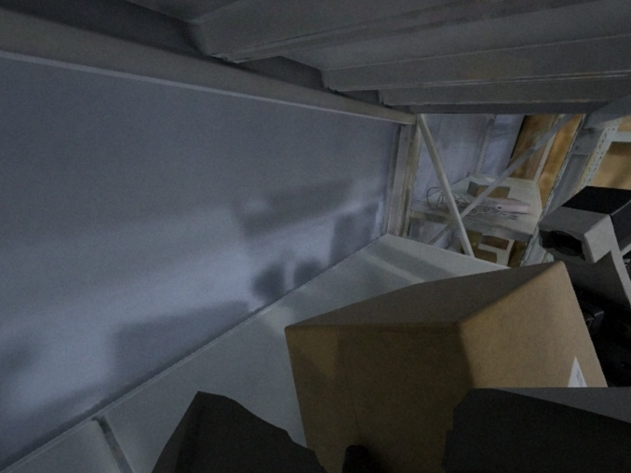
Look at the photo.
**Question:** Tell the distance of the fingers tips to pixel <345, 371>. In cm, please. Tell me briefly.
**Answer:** Distance is 3.2 cm.

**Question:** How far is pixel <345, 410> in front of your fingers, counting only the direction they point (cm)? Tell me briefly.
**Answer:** That'd be 0.9 cm.

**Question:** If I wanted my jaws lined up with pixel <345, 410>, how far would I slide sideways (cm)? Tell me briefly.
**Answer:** For pixel <345, 410>: 0.4 cm left.

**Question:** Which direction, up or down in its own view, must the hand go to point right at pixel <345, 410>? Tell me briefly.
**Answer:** Up.

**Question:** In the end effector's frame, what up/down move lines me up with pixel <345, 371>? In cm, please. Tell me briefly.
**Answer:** It's 3.0 cm up.

